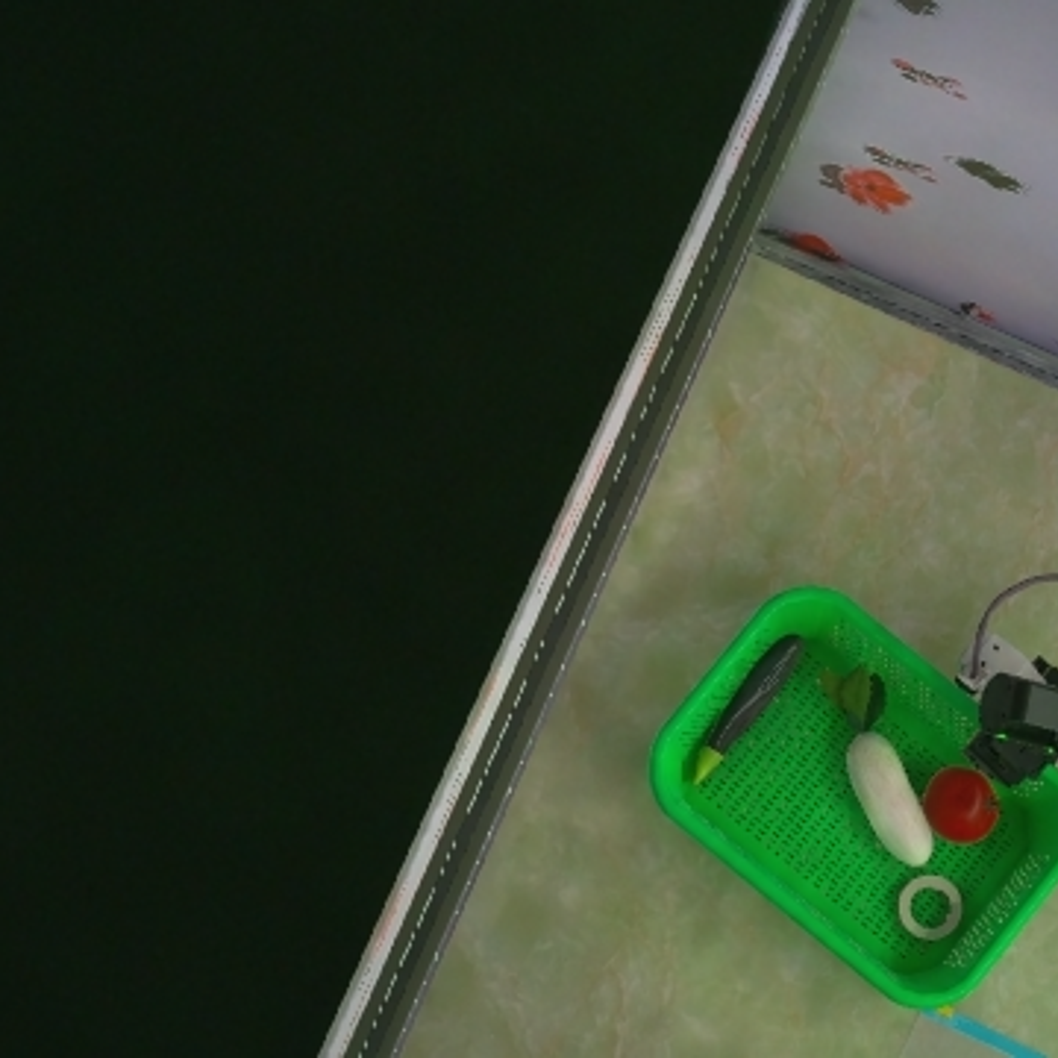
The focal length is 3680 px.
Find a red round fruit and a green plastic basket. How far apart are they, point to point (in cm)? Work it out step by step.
Red round fruit: pixel (971, 818), depth ≈ 344.6 cm
Green plastic basket: pixel (1056, 800), depth ≈ 344.7 cm
Gap in the image plane ≈ 8.2 cm
Depth gap = 344.7 - 344.6 = 0.1 cm
Straight-line distance = √(gap in the image plane² + depth gap²) = √(8.2² + 0.1²) = 8.2 cm
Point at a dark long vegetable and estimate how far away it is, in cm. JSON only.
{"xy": [759, 689], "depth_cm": 348.3}
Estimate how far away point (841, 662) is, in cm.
352.6
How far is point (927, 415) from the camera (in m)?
3.579
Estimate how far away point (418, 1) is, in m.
4.422
